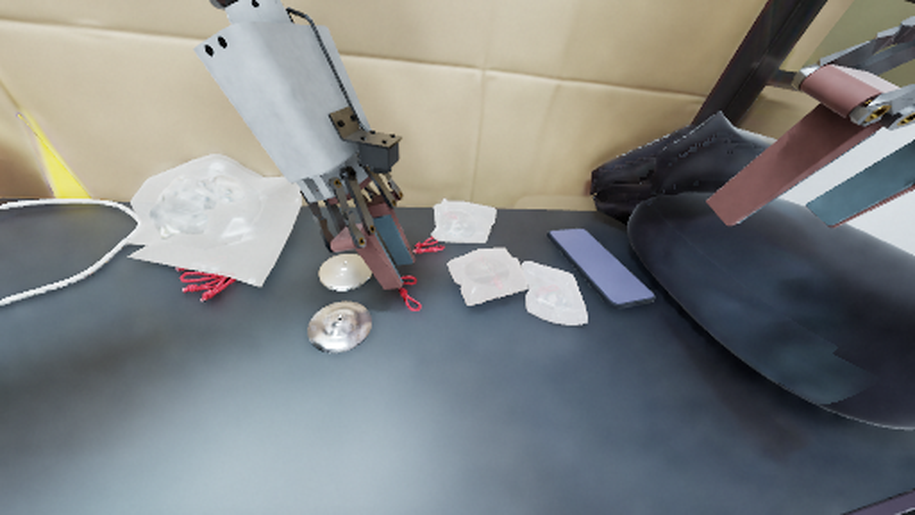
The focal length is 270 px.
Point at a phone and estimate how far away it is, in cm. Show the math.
Pixel: (576, 242)
Endpoints: (561, 229), (636, 305)
Size in pixels = √((636 − 561)² + (305 − 229)²) = 107 px
True size ≈ 14.5 cm
Depth = focal length × true size ÷ size in pixels = 270 × 14.5 ÷ 107 = 36.6 cm
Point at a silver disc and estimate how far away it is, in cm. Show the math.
Pixel: (336, 331)
Endpoints: (309, 327), (371, 327)
Size in pixels = 371 − 309 = 62 px
True size ≈ 5.2 cm
Depth = focal length × true size ÷ size in pixels = 270 × 5.2 ÷ 62 = 22.6 cm
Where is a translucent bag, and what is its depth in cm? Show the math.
Pixel: (553, 294)
Endpoints: (525, 295), (578, 290)
Size in pixels = √((578 − 525)² + (295 − 290)²) = 53 px
True size ≈ 5.6 cm
Depth = focal length × true size ÷ size in pixels = 270 × 5.6 ÷ 53 = 28.5 cm
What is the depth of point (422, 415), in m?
0.201
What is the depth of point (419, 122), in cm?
34.3
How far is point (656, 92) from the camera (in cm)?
37.3
